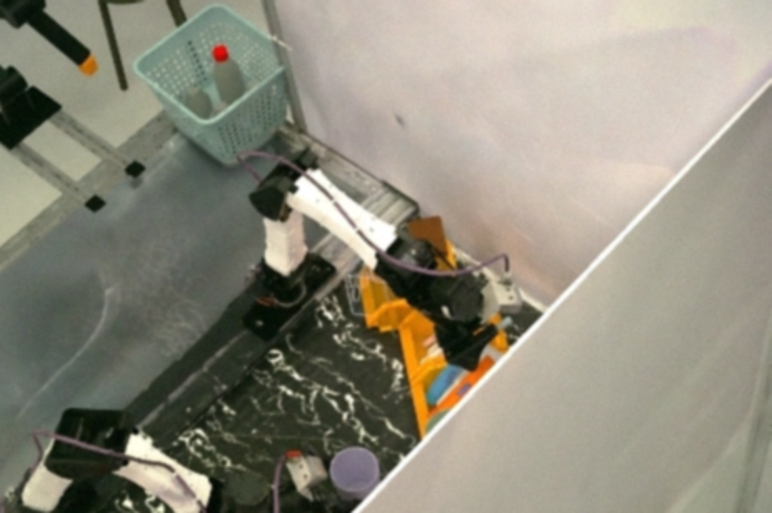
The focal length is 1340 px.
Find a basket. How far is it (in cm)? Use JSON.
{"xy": [150, 62], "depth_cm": 272.8}
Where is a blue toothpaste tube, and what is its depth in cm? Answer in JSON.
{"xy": [451, 377], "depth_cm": 229.5}
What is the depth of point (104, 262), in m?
2.644
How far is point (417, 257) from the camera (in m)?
2.087
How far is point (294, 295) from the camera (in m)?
2.481
